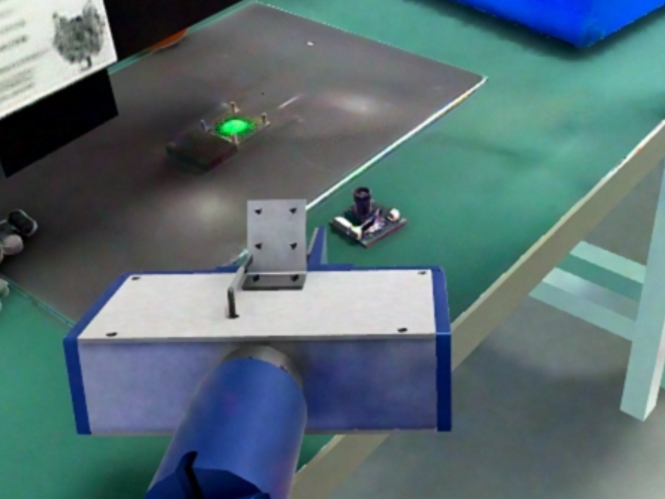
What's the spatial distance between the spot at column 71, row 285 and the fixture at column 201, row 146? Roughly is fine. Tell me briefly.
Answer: That's roughly 16 centimetres.
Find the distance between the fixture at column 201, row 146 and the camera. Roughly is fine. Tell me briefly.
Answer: The fixture at column 201, row 146 sits about 72 centimetres away.
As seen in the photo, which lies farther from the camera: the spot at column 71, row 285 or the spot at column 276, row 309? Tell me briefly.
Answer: I'd go with the spot at column 71, row 285.
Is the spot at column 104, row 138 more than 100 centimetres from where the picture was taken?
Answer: Nope.
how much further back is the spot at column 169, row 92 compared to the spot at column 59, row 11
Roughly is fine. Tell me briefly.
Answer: About 26 centimetres further away.
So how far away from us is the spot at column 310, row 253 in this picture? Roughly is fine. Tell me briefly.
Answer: The spot at column 310, row 253 sits about 50 centimetres away.
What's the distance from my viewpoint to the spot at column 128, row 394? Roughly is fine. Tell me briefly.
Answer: Roughly 38 centimetres.
